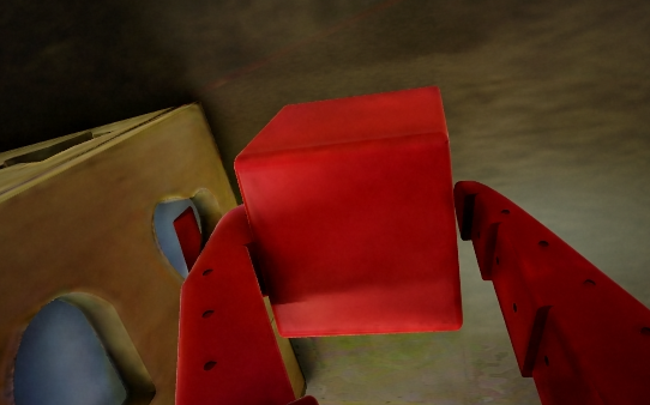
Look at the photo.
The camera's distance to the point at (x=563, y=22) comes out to 0.159 m.
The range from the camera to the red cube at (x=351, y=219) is 0.086 m.
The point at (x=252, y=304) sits 0.077 m from the camera.
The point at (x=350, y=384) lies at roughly 0.231 m from the camera.
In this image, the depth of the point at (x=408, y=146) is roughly 0.079 m.
